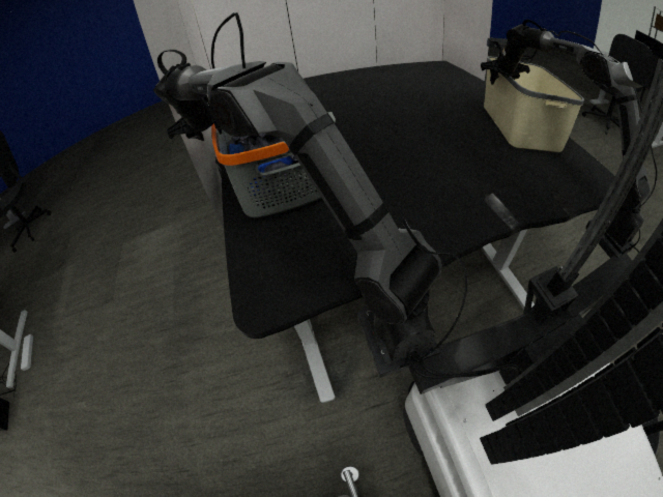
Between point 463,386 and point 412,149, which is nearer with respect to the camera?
point 463,386

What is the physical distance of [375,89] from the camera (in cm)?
115.8

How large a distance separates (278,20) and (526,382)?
5.034 ft

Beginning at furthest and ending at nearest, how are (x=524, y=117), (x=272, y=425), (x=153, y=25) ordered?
(x=272, y=425), (x=524, y=117), (x=153, y=25)

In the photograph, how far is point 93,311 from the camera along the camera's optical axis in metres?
1.500

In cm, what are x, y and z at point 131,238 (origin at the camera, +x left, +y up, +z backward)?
(141.5, 6.9, -186.9)

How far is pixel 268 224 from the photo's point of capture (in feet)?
2.324

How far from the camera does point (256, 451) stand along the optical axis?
3.283 ft

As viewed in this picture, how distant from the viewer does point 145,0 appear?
443 mm

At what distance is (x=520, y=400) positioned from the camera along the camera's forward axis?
1.299 ft

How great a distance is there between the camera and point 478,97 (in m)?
1.064

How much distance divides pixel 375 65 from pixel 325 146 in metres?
1.410

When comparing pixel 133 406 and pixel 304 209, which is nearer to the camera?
pixel 304 209

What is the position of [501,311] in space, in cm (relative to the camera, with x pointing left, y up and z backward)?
(-78.8, -29.0, -126.2)

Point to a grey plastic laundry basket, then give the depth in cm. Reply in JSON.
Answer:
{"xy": [243, 164], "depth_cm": 58.3}

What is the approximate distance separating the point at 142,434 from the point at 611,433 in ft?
5.138

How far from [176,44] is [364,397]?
1.365 m

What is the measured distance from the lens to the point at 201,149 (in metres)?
0.817
